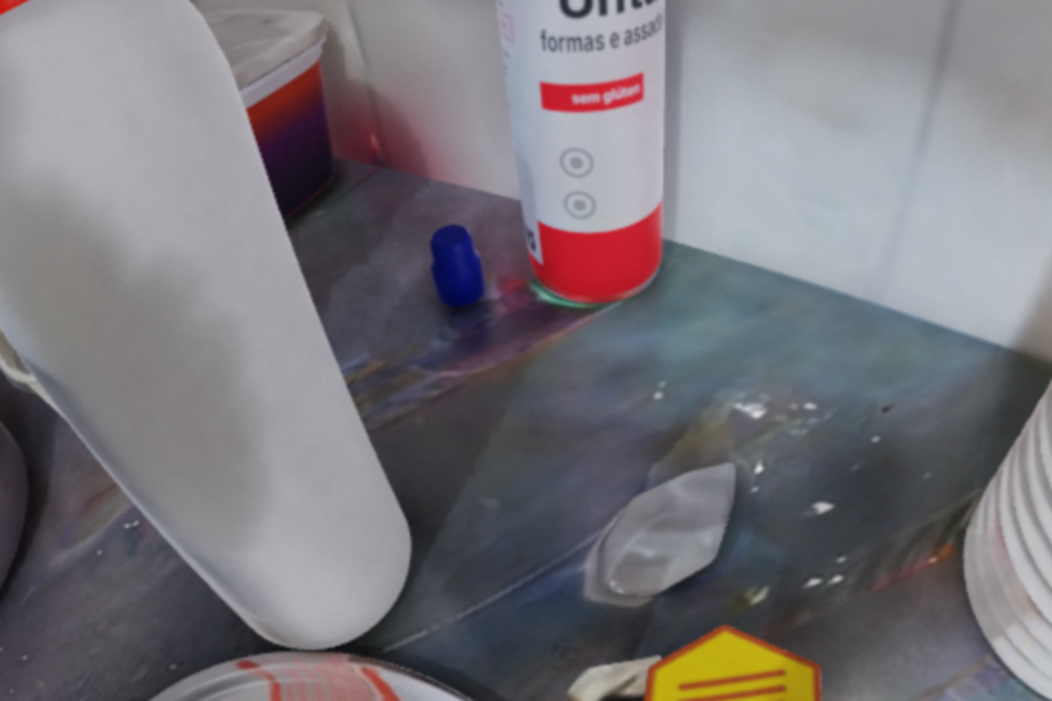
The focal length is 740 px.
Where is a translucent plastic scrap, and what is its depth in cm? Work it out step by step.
Pixel: (652, 551)
Endpoints: (596, 574), (733, 495)
Size in pixels = √((733 − 596)² + (574 − 495)²) = 158 px
Physical size ≈ 5.3 cm
Depth = focal length × physical size ÷ size in pixels = 740 × 5.3 ÷ 158 = 24.8 cm
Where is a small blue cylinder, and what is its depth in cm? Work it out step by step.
Pixel: (460, 282)
Endpoints: (446, 226), (465, 304)
Size in pixels = √((465 − 446)² + (304 − 226)²) = 80 px
Physical size ≈ 3.4 cm
Depth = focal length × physical size ÷ size in pixels = 740 × 3.4 ÷ 80 = 31.4 cm
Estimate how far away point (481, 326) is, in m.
0.308
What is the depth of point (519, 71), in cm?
24.2
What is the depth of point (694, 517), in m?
0.240
